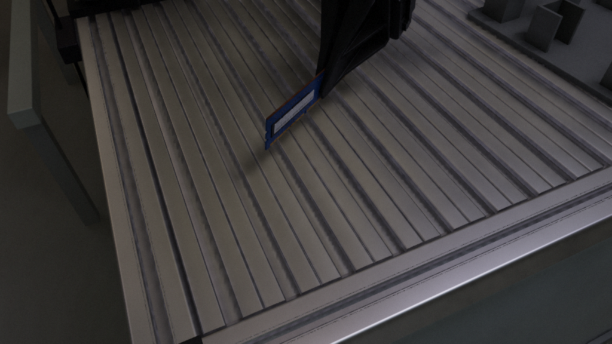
Quick check: how far is the spot at pixel (548, 87) from the ram stick at pixel (309, 97)?
about 26.0 centimetres
Tell me which of the spot at pixel (444, 170) and the spot at pixel (339, 292) is more distant from the lens.
the spot at pixel (444, 170)
how far away is the ram stick at pixel (309, 97) from the camera in this shot
about 35.3 centimetres
Compared with the spot at pixel (174, 230), is the spot at pixel (185, 67) closer to the camera? Yes or no?
no
Is the gap between the camera and the spot at pixel (548, 87) smaller than 60 centimetres? Yes or no?
yes
Based on this photo, what's the distance between the spot at pixel (185, 67) and the spot at pixel (520, 98)?
about 35.0 centimetres
How much distance separates the camera from the spot at pixel (520, 98)?
about 42.9 centimetres
Can you estimate how far the spot at pixel (444, 170) is from the spot at pixel (339, 292)?
about 14.9 centimetres
